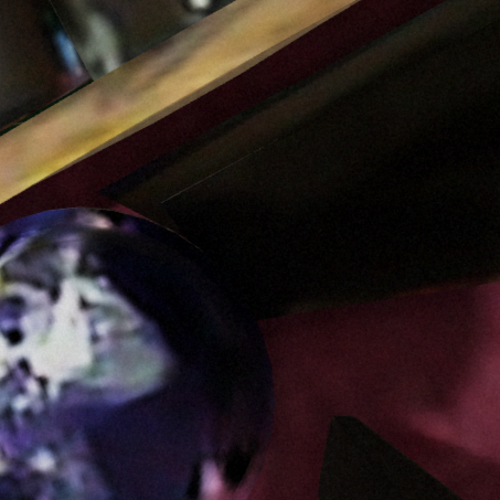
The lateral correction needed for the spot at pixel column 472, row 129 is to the right.
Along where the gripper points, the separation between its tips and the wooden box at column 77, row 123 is 1.2 centimeters.
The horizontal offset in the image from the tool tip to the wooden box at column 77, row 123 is 0.1 centimeters right.
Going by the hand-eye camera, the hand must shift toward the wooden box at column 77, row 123 up.
